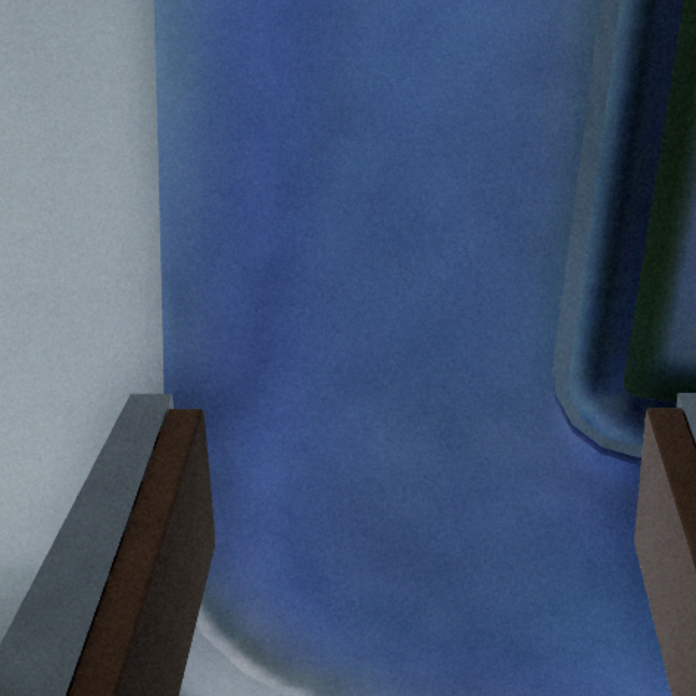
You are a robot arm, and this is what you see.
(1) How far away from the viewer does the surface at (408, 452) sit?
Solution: The camera is 12.9 cm from the surface at (408, 452).
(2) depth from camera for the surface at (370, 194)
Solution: 11.8 cm.
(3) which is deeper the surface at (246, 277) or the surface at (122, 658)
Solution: The surface at (246, 277).
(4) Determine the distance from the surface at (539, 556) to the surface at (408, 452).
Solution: Close to 1.8 cm.
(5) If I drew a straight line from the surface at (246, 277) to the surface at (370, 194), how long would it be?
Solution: ~1.5 cm
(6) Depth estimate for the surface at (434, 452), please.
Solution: Somewhere near 12.9 cm.
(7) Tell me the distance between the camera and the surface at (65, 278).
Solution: That's 13.0 cm.
